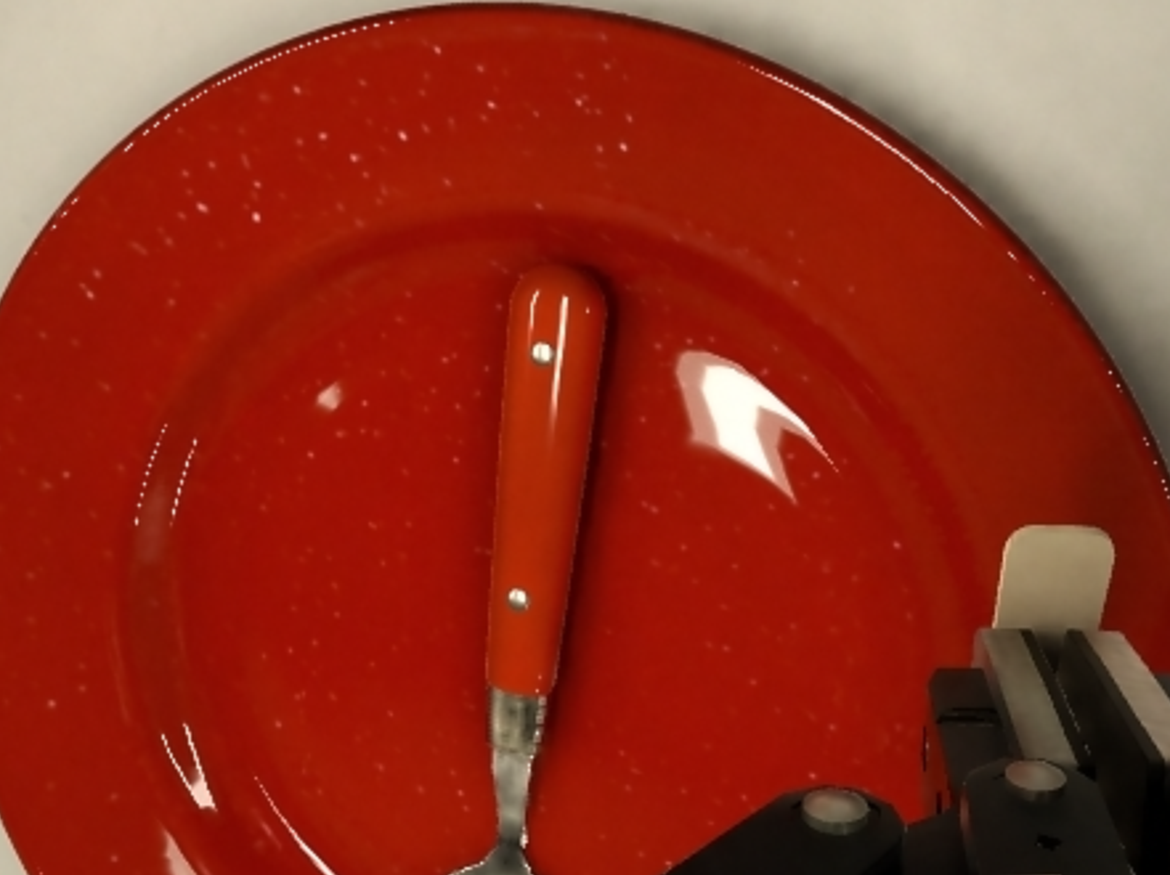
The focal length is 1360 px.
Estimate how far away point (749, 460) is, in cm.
26.3
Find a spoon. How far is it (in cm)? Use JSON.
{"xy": [539, 404], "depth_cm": 25.9}
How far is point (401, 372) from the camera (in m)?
0.276
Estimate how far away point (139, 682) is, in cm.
29.6
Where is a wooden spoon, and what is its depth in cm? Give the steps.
Pixel: (1043, 579)
Edges: (997, 589), (1103, 605)
Span in the image = √((1103 - 997)² + (605 - 589)²) = 107 px
True span ≈ 1.3 cm
Depth = focal length × true span / span in the image = 1360 × 1.3 / 107 = 16.5 cm
